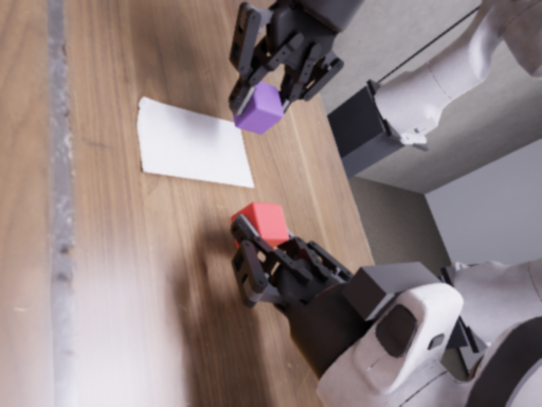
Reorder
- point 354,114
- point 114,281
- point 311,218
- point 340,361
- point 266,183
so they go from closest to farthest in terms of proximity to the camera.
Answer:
point 340,361 < point 114,281 < point 266,183 < point 311,218 < point 354,114

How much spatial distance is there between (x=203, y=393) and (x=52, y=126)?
288 millimetres

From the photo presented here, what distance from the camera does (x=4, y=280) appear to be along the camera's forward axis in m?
0.271

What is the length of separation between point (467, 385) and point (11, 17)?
51.0 cm

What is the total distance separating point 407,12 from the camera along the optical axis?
1290 mm

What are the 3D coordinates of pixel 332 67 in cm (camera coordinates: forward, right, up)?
(40.1, 6.9, 15.1)

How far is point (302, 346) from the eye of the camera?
288 millimetres

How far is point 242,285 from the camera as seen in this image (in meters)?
0.303

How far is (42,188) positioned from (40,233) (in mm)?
42

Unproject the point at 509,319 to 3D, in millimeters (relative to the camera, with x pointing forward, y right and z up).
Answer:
(683, 451, -219)

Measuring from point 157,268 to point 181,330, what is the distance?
0.207ft

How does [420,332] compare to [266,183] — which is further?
[266,183]

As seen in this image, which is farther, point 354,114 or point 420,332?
point 354,114

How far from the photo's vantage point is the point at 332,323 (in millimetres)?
273

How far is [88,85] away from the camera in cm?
38.9

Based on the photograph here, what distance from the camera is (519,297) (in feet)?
2.178

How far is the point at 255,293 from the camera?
288 mm
